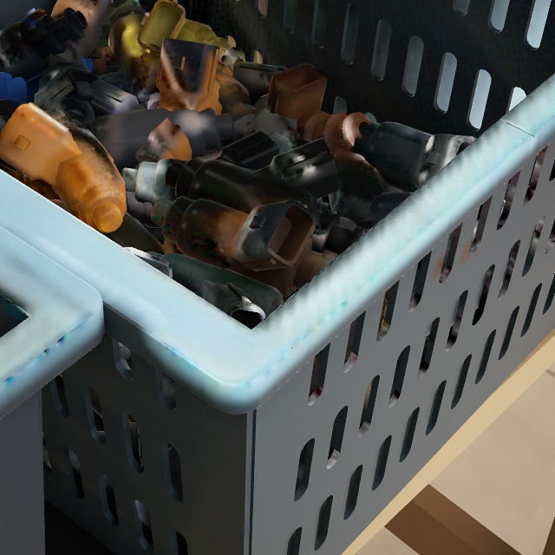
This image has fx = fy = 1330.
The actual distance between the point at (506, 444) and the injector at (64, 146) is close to 125.8 centimetres.
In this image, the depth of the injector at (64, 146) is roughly 37.7 centimetres.
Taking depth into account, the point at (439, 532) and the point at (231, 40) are 73.0 centimetres apart.
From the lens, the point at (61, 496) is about 35.8 centimetres away.
